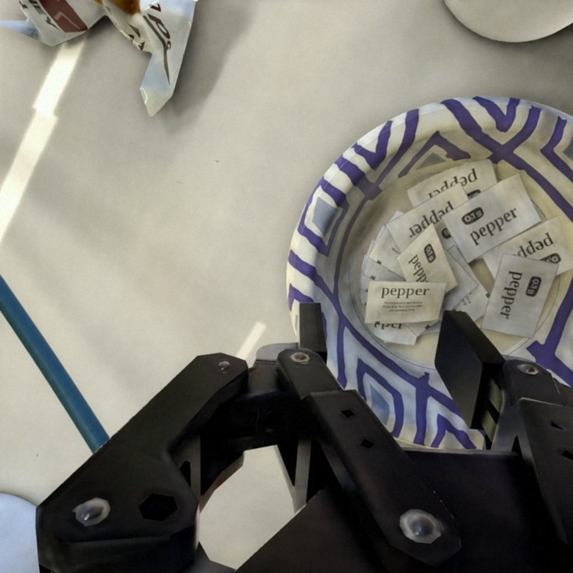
**Question:** Is the distance from the camera to the spot at pixel (84, 490) greater than the distance to the pepper packet at (409, 303)? Return a boolean.
**Answer:** false

**Question:** please estimate depth for the spot at pixel (558, 222)
Write numbers in words.
**Answer:** twenty-two centimetres

**Question:** I need to know which is nearer the camera, the spot at pixel (114, 33) or the spot at pixel (123, 541).
**Answer:** the spot at pixel (123, 541)

**Question:** Could you tell me how far apart the spot at pixel (173, 259) and the pepper packet at (409, 303) really are? Write numbers in words.
**Answer:** twelve centimetres

**Question:** Can you tell how far the spot at pixel (46, 60) is from the camera? Write numbers in words.
**Answer:** twenty-three centimetres

